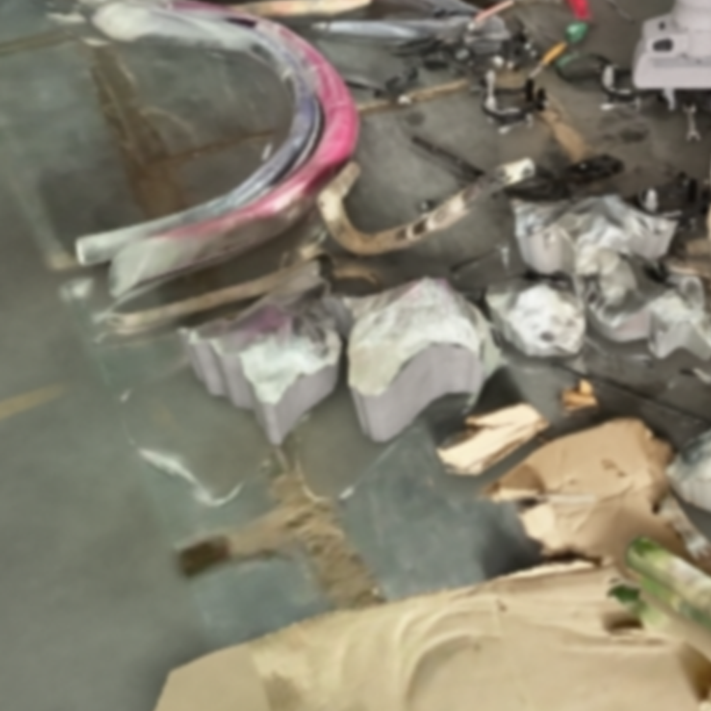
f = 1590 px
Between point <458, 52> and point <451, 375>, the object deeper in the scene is point <458, 52>.
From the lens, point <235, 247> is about 8 feet away.
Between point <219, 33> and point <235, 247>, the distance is 2 feet.
